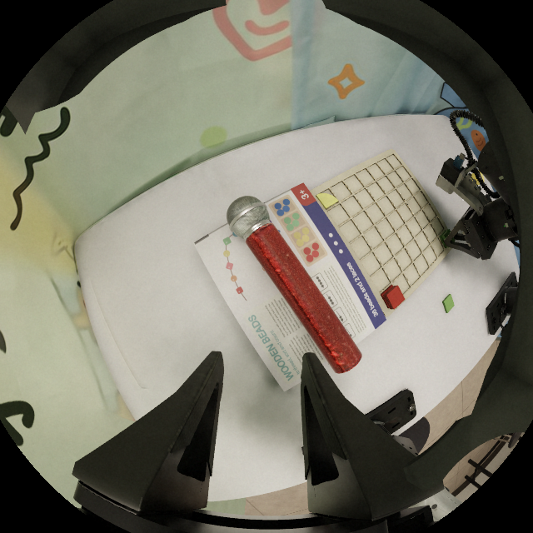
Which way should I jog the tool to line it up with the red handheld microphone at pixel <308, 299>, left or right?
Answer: Relative to the gripper, the red handheld microphone is on the right.
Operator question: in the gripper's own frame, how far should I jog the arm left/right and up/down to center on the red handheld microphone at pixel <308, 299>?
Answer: The alignment correction needed for the red handheld microphone at pixel <308, 299> in gripper coordinates is 0.042 m right and 0.041 m down.
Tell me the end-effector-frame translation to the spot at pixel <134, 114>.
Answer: The TCP reaches the spot at pixel <134, 114> after a tool-frame translation of 0.150 m left, 0.161 m up and 0.159 m forward.
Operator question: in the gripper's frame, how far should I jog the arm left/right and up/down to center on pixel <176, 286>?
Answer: The in-plane displacement from the gripper axis to pixel <176, 286> amounts to 0.127 m left and 0.069 m down.
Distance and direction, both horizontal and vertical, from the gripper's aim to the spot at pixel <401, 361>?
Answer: The gripper is lined up with the spot at pixel <401, 361> once it moves 0.216 m right and 0.174 m down.
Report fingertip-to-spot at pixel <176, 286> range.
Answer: From the end effector fingertips to the spot at pixel <176, 286> it is 0.220 m.
